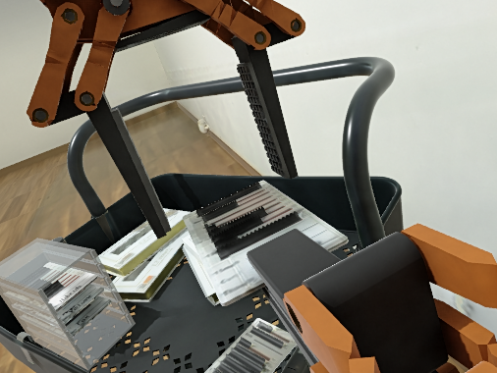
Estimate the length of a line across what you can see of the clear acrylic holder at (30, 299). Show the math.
True size: about 14.0 cm
Edge pixels: (28, 244), (104, 354)
Size in pixels = sqrt((104 - 28)^2 + (354 - 244)^2) = 134 px
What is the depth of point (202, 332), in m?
0.38
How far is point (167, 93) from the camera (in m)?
0.55
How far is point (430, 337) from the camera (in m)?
0.08
